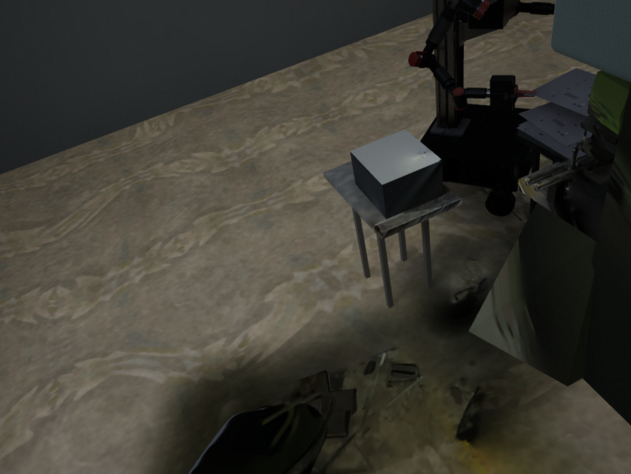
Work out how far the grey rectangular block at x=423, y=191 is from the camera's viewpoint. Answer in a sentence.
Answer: From the lens, the grey rectangular block at x=423, y=191 is about 2.06 metres away.
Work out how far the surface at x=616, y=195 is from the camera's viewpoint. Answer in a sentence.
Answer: From the lens, the surface at x=616, y=195 is about 1.50 metres away.
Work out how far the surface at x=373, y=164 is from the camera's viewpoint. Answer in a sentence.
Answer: From the lens, the surface at x=373, y=164 is about 2.07 metres away.
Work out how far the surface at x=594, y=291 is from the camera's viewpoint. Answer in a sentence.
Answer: From the lens, the surface at x=594, y=291 is about 1.78 metres away.
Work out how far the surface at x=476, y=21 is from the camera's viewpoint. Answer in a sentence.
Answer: From the lens, the surface at x=476, y=21 is about 2.40 metres away.
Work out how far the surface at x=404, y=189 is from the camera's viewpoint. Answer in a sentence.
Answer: From the lens, the surface at x=404, y=189 is about 2.02 metres away.
